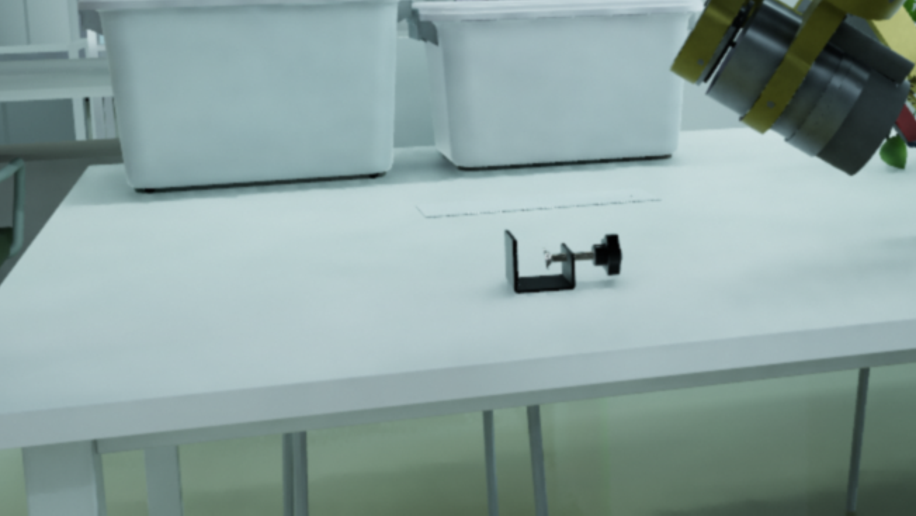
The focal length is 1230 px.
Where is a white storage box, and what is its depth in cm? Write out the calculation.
Position in the image: (526, 63)
Edge pixels: (430, 89), (682, 92)
Size in the image = sqrt((682 - 430)**2 + (92 - 89)**2) = 252 px
Physical size ~ 37.3 cm
Depth = focal length * physical size / size in the image = 1230 * 37.3 / 252 = 182.1 cm
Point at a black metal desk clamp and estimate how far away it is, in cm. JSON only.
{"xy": [611, 266], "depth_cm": 109.1}
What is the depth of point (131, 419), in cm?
82.5
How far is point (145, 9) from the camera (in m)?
1.583
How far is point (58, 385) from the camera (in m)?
0.857
